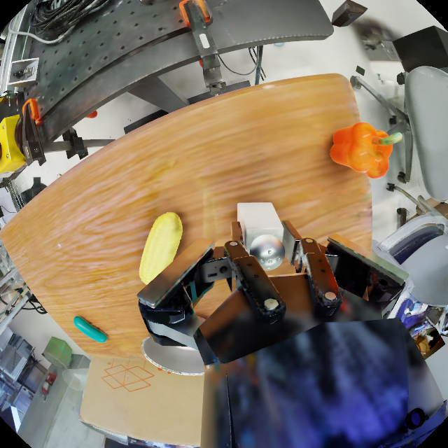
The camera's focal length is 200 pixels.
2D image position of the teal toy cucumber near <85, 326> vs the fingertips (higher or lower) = lower
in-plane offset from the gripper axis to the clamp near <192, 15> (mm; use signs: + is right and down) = [-62, -218]
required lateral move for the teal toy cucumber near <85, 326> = left
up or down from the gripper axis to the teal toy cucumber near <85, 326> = down
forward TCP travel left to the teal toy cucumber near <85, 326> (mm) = 20
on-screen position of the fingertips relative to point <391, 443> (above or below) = above
